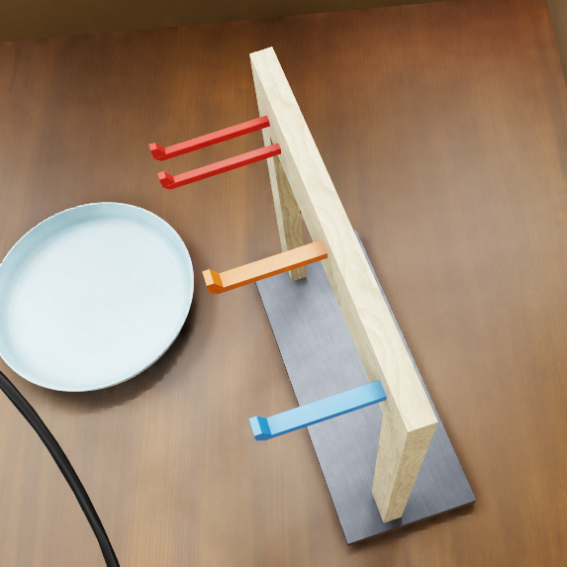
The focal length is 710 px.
> Which of the spot at [176, 410] and the stand at [405, 470] is the camera farther from?
the spot at [176, 410]
> In this picture, how far from the camera is the light blue plate at [121, 306]?
62.8 centimetres
> Range to the spot at [426, 56]?
73.6 centimetres
> Range to the spot at [127, 446]?
57.0 centimetres
> The spot at [228, 353] and the spot at [493, 5]: which of them is farther from the lens?
the spot at [493, 5]
> Can you tell how much farther the camera is from the spot at [317, 511] than from the spot at [297, 111]?
14.1 centimetres
> Between the stand at [405, 470] and the light blue plate at [121, 306], how far is it?
33.8 centimetres
